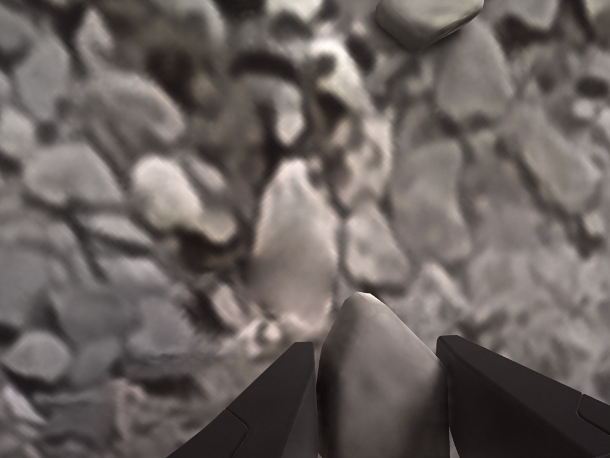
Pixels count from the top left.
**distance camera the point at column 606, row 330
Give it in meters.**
0.175 meters

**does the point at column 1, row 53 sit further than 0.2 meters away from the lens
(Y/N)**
N

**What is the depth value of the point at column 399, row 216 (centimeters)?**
16.2 centimeters

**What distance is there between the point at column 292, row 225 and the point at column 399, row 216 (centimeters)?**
3.3 centimeters

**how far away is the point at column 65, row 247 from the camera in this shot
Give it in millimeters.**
151 millimeters

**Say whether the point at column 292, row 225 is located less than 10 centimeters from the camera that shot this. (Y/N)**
N

